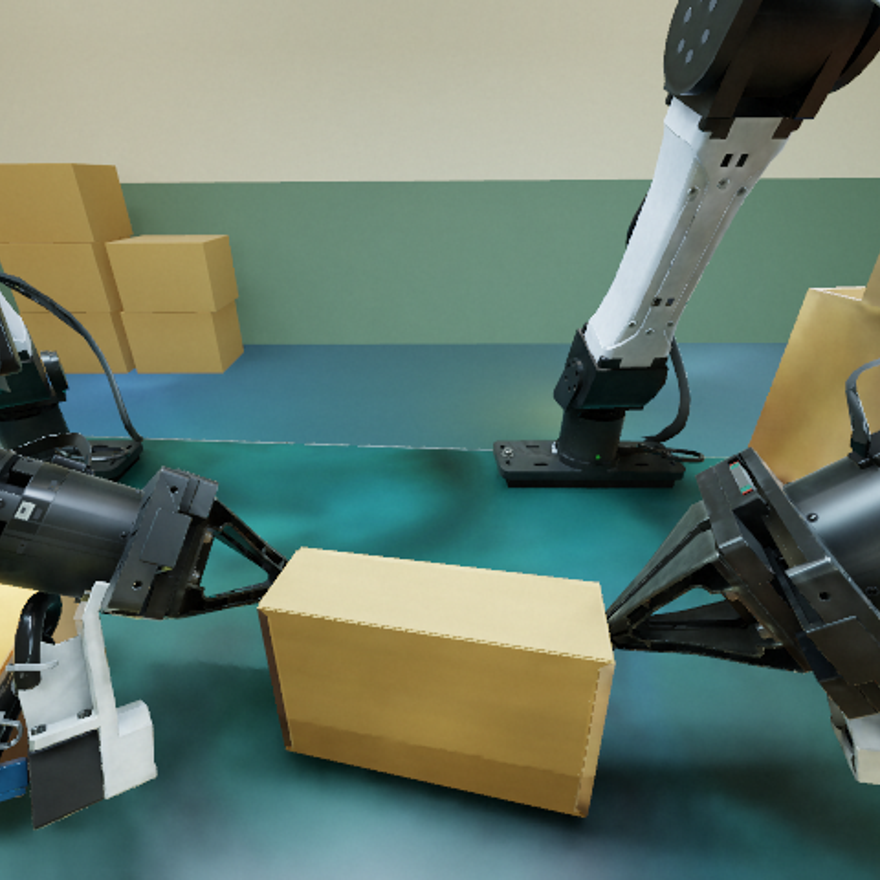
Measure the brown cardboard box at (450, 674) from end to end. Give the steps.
Real size ≈ 16.7 cm
Endpoints: (264, 640), (608, 703)
Apparent size = √((608 - 264)² + (703 - 640)²) = 350 px
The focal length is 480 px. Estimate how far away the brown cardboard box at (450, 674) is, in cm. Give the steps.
Distance from the camera = focal length · real size / apparent size = 480 · 16.7 / 350 = 22.9 cm
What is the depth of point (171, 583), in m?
0.234
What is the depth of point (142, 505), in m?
0.233
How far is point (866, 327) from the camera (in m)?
0.380
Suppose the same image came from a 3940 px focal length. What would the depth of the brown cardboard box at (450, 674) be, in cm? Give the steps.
Distance from the camera = focal length · real size / apparent size = 3940 · 16.7 / 350 = 188.0 cm
